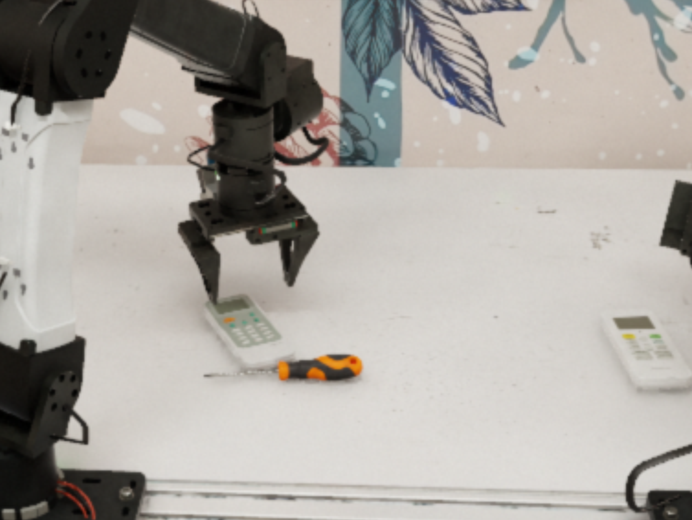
**Question:** What is the depth value of the white remote control at pixel (632,327)?
**Answer:** Approx. 121.4 centimeters

**Question:** I want the depth gap: how far behind the point at (472,519) is the point at (353,384)?
**Answer:** Approx. 17.2 centimeters

**Question:** Which object, the point at (663,447) or the point at (54,302), has more distance to the camera?
**Answer:** The point at (663,447)

**Question:** What's the z-distance of the point at (571,146) from the camera?
**Answer:** Approx. 166.7 centimeters

